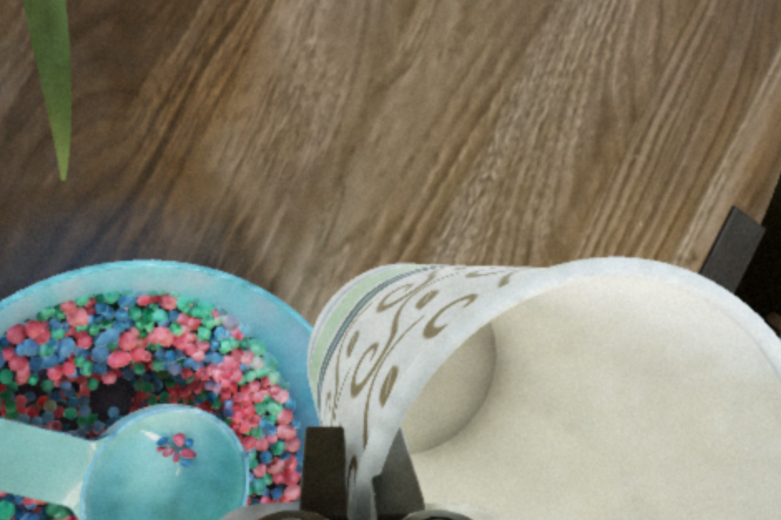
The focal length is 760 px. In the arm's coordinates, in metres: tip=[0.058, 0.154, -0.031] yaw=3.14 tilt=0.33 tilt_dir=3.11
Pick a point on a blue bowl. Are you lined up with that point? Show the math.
Blue bowl: pixel (258, 314)
Spot straight below the gripper: (341, 464)
Error right in the image: about 0.019 m, after correcting for the viewing angle (in raw pixels, the point is left of the landing spot)
Error up in the image: about -0.004 m
Image right, in the arm's axes = (cos(yaw), sin(yaw)) = (cos(3.14), sin(3.14)) = (-1.000, 0.002)
Image up, in the arm's axes = (-sin(yaw), cos(yaw)) = (-0.002, -1.000)
Move = error right * image right + error up * image up = 0.019 * (-1.000, 0.002) + (-0.004) * (-0.002, -1.000) = (-0.019, 0.004) m
Target = tip + move = (0.058, 0.154) + (-0.019, 0.004) = (0.039, 0.158) m
Distance to move = sqrt((-0.019)^2 + 0.004^2) = 0.019 m
Lined up (within 0.02 m)? 0.019 < 0.02, so yes
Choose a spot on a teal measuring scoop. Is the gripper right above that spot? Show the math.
Teal measuring scoop: pixel (145, 457)
Spot straight below the gripper: (341, 464)
Error right in the image: about -0.024 m
Error up in the image: about -0.060 m
Image right, in the arm's axes = (cos(yaw), sin(yaw)) = (cos(3.14), sin(3.14)) = (-1.000, 0.002)
Image up, in the arm's axes = (-sin(yaw), cos(yaw)) = (-0.002, -1.000)
Move = error right * image right + error up * image up = -0.024 * (-1.000, 0.002) + (-0.060) * (-0.002, -1.000) = (0.024, 0.060) m
Target = tip + move = (0.058, 0.154) + (0.024, 0.060) = (0.082, 0.214) m
Distance to move = sqrt(0.024^2 + 0.060^2) = 0.065 m
Lined up (within 0.02 m)? 0.065 >= 0.02, so no
